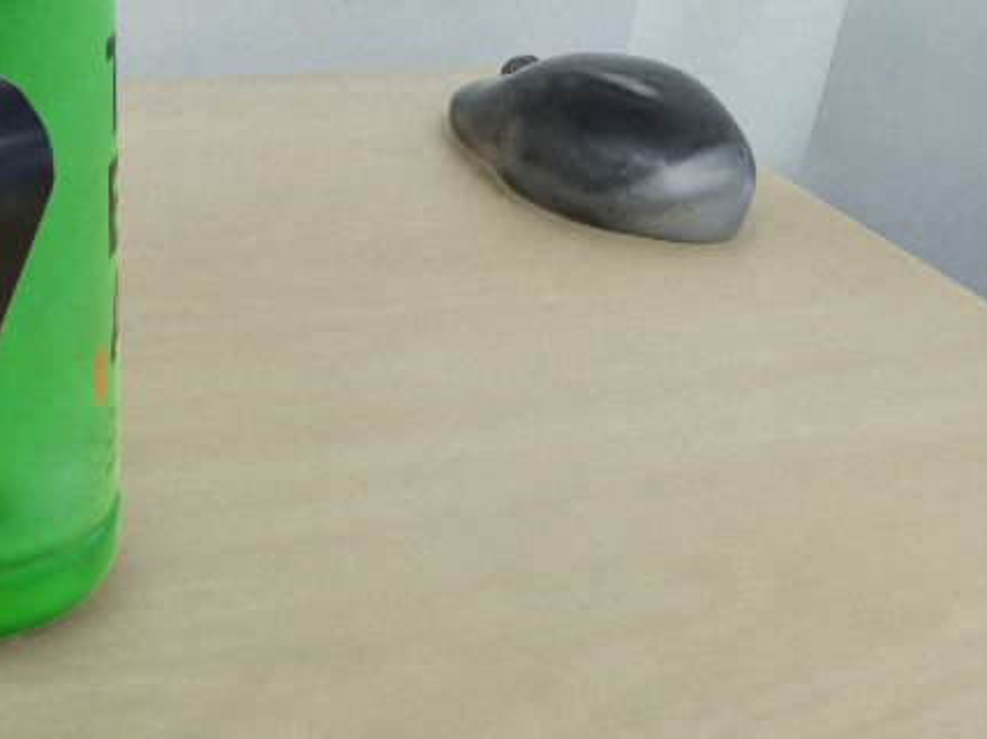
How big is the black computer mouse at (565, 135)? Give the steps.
Actual size ~ 11.5 cm
Endpoints: (448, 119), (755, 163)
Size in pixels = sqrt((755 - 448)**2 + (163 - 119)**2) = 310 px
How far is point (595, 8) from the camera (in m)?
0.794
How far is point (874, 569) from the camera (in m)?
0.374
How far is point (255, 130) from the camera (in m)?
0.587
